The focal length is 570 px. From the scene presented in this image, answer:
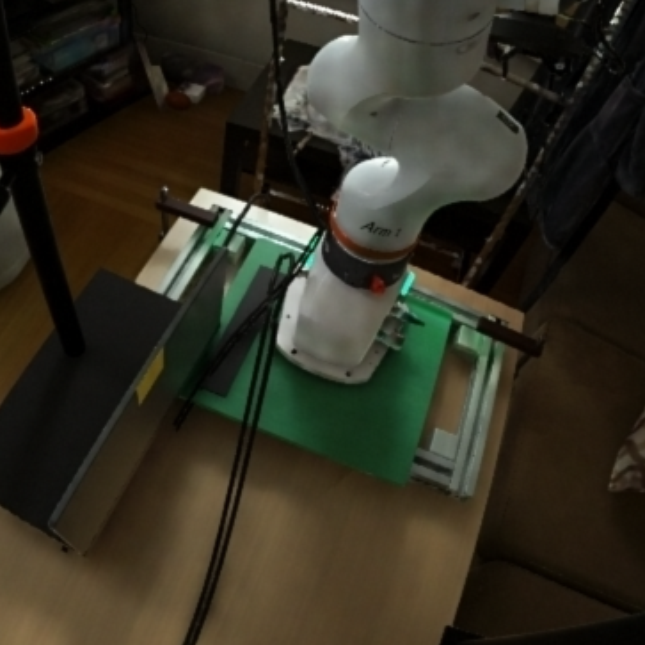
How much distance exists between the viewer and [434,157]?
1.819ft

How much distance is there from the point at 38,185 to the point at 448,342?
661 mm

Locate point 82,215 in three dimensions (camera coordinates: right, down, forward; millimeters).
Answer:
(-814, -378, 1831)

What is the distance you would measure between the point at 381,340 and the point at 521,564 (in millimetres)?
591

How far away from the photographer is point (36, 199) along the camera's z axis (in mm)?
480

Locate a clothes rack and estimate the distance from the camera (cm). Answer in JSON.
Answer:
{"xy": [612, 31], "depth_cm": 100.4}

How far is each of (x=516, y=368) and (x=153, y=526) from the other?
24.50 inches

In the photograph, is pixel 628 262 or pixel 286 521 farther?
pixel 628 262

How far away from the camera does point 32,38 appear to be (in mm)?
1705

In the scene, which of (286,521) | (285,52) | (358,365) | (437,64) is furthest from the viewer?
(285,52)

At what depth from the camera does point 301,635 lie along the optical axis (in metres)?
0.634

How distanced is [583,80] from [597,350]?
0.646 meters

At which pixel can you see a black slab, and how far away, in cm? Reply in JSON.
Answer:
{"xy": [52, 430], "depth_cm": 65.0}

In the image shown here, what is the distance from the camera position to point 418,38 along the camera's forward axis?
15.30 inches

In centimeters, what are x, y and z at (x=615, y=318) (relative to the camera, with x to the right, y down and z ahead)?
(78.5, -2.2, 140.5)

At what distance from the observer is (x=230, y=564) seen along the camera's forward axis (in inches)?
26.26

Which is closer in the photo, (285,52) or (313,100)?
(313,100)

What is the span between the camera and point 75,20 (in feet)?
5.709

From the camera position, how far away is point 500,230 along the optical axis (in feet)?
5.056
